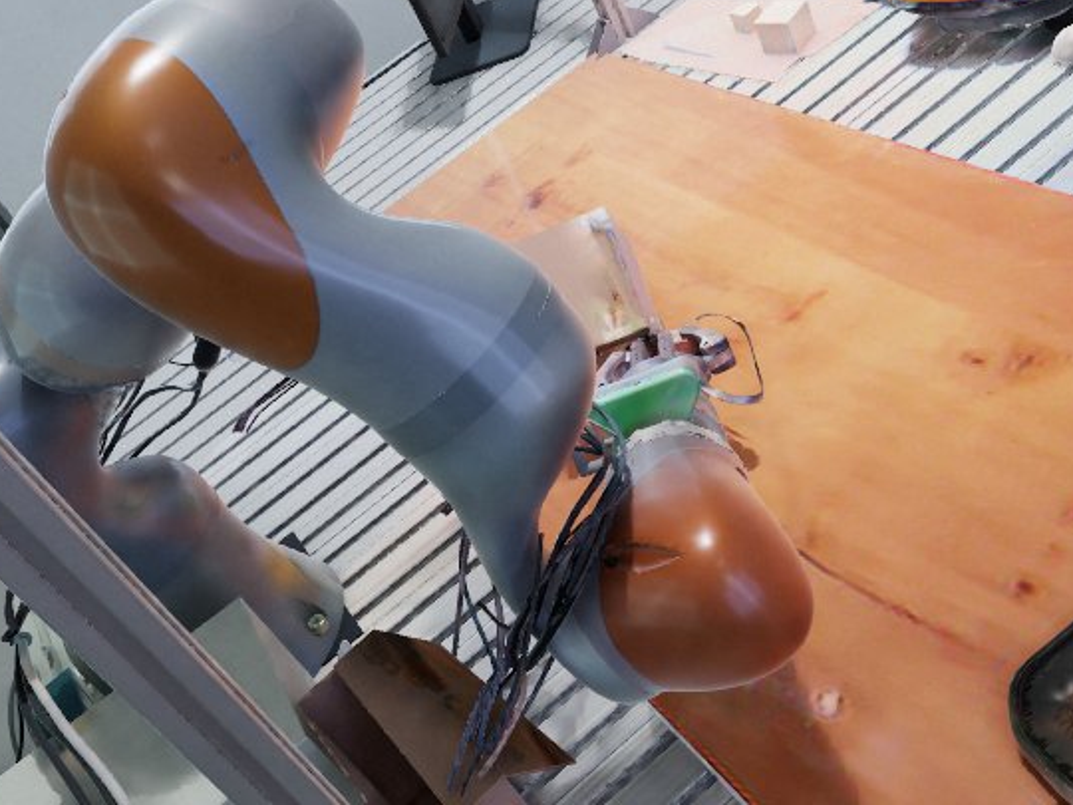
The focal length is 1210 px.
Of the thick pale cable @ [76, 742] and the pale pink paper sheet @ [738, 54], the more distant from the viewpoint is the pale pink paper sheet.
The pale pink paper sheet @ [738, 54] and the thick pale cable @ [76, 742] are 3.7 ft apart.
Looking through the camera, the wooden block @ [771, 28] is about 4.8 ft away.
